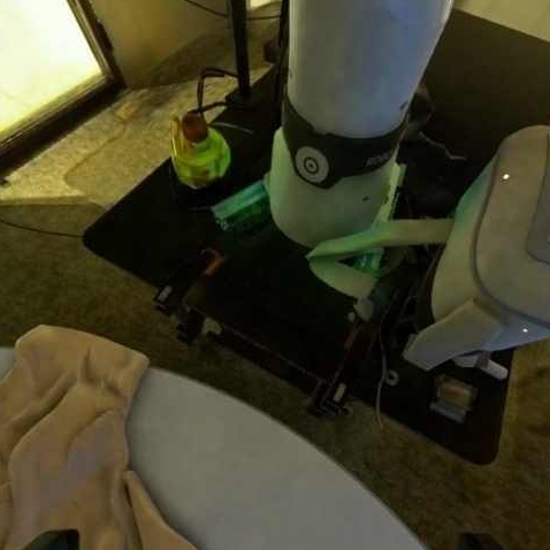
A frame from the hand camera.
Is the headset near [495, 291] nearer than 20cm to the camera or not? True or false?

true

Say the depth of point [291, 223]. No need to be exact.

I'd estimate 33cm.

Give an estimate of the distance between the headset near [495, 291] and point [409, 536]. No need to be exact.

About 29cm, straight-line.

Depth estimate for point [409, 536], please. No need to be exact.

Approximately 23cm.

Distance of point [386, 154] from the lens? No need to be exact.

Point [386, 154] sits about 25cm away.

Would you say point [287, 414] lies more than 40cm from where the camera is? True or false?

true

